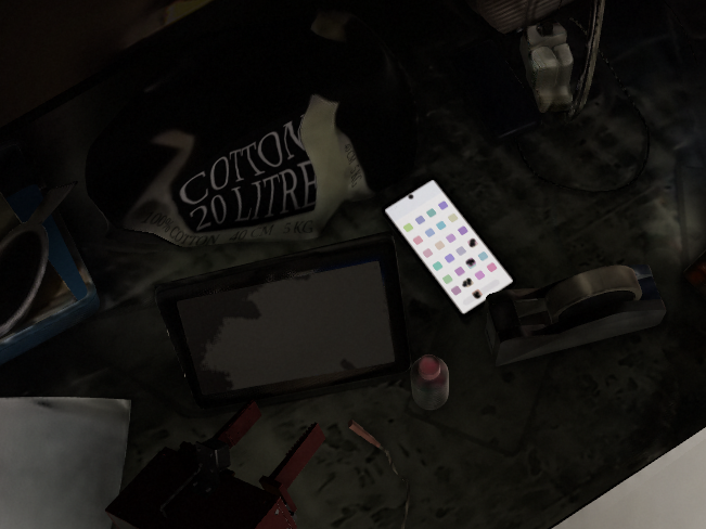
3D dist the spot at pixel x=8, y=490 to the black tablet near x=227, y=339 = 29 cm.
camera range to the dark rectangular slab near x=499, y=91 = 131 cm.
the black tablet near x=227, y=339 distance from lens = 115 cm.
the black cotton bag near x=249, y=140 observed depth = 119 cm.
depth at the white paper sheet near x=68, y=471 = 119 cm.
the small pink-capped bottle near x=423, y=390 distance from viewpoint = 112 cm.
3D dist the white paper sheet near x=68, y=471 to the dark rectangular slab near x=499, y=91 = 67 cm.
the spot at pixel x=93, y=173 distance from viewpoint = 123 cm.
